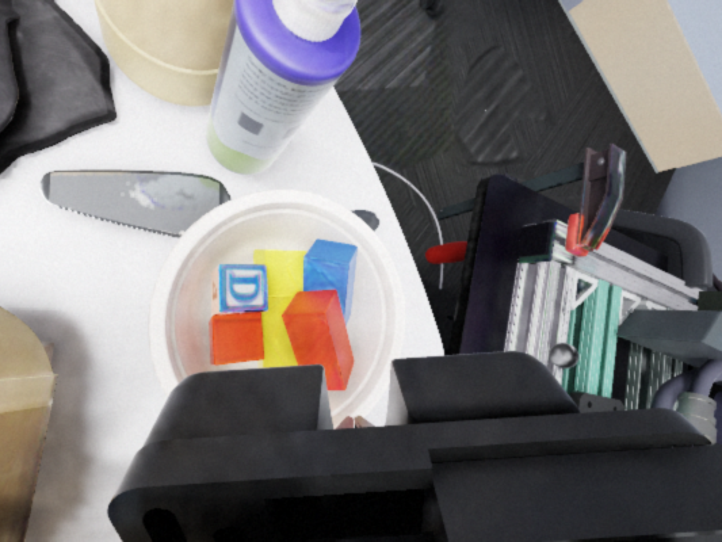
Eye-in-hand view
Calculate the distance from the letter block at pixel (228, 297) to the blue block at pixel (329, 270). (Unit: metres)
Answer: 0.063 metres
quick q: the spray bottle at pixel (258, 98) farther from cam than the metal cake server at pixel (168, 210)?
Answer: no
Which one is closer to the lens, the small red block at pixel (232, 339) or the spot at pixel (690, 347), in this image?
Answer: the small red block at pixel (232, 339)
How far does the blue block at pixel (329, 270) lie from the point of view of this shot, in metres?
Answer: 0.229 metres
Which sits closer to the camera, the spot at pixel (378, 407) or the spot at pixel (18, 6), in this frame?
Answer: the spot at pixel (18, 6)
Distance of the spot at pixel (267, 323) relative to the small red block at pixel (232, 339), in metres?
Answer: 0.025 metres
